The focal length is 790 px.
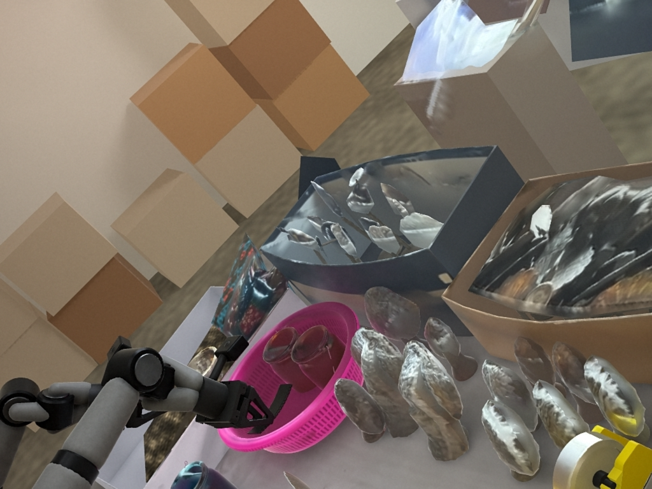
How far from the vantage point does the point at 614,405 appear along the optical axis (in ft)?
2.725

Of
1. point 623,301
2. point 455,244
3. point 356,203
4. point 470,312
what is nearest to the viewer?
point 623,301

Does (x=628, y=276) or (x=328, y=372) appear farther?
(x=328, y=372)

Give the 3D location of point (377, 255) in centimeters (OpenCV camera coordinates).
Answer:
(10.4, 2.3, 159.0)

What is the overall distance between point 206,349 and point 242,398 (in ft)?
0.975

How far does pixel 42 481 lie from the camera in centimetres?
102.1

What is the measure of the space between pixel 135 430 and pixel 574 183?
1.067m

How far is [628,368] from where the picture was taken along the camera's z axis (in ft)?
3.072

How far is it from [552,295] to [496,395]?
0.143 meters

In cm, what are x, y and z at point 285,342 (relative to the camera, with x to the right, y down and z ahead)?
(-7.4, 17.9, 143.0)

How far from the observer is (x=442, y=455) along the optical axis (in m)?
1.064

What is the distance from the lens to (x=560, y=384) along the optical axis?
1021mm

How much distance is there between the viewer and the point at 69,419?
49.85 inches

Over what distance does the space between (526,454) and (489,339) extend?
0.735 feet

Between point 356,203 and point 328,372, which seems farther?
point 356,203

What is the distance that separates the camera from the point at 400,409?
1.143m

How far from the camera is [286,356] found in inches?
53.41
